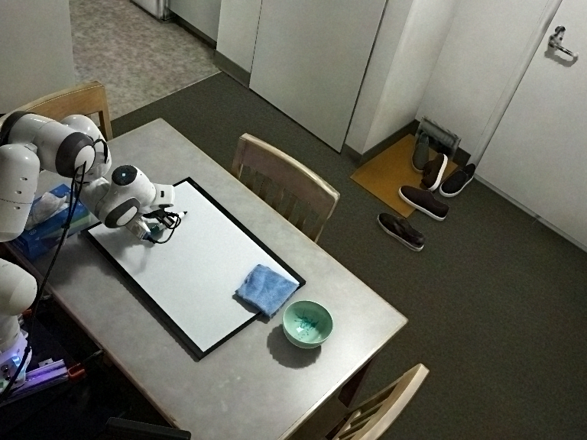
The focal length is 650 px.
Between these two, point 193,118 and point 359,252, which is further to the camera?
point 193,118

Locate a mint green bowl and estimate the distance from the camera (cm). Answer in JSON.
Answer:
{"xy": [308, 333], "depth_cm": 191.2}

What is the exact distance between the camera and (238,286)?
77.77 inches

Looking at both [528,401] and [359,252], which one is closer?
[528,401]

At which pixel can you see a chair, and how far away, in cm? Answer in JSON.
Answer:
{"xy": [319, 189], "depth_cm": 219.1}

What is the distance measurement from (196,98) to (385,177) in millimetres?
1204

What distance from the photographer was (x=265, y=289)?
1.95m

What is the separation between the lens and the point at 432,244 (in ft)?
10.94

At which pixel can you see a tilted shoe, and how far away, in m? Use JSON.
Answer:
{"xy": [436, 173], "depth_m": 3.583}

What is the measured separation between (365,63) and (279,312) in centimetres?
172.9

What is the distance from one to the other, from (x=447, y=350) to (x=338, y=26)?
5.480ft

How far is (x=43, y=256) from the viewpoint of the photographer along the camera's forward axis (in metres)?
1.94

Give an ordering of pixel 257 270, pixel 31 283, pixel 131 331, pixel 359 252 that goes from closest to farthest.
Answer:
pixel 31 283 → pixel 131 331 → pixel 257 270 → pixel 359 252

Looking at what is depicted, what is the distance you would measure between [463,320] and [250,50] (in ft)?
6.44

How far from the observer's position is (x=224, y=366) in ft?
5.90

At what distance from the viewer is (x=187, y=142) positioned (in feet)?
7.88

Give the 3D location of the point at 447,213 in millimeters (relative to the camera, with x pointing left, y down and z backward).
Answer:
(-839, -35, -3518)

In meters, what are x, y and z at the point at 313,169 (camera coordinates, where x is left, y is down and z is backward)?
(-0.112, -0.277, -3.569)

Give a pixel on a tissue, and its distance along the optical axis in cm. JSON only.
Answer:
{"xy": [51, 202], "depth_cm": 186.8}

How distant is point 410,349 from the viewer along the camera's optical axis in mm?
2866

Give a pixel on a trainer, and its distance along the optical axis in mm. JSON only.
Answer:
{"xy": [407, 233], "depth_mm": 3260}

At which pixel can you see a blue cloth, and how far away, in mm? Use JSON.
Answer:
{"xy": [267, 296], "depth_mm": 1937}

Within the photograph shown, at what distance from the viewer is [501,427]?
2.68m
